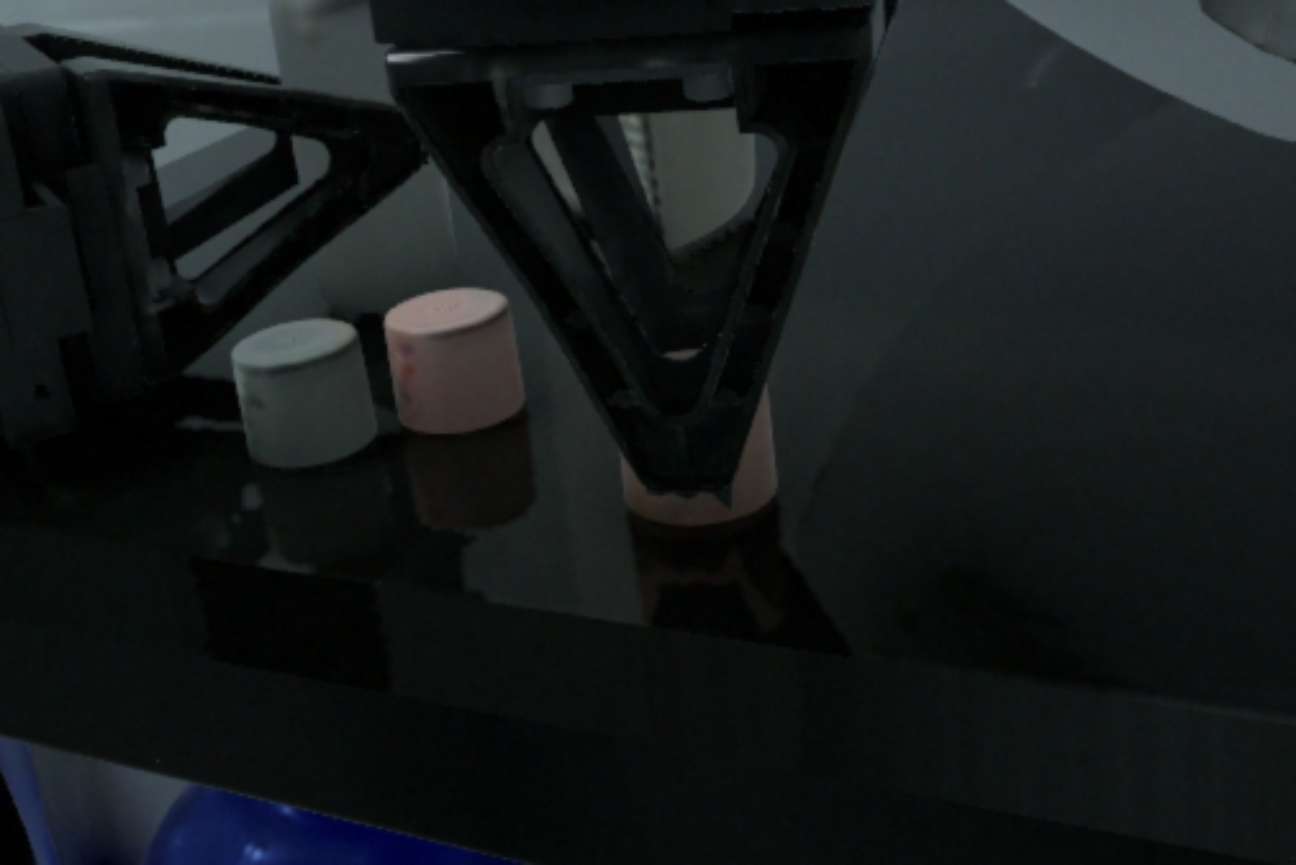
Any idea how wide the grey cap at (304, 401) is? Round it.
about 1 inch

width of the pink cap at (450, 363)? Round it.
about 1 inch

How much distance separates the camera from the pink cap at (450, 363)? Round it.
about 12 inches

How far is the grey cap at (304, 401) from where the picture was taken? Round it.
about 12 inches

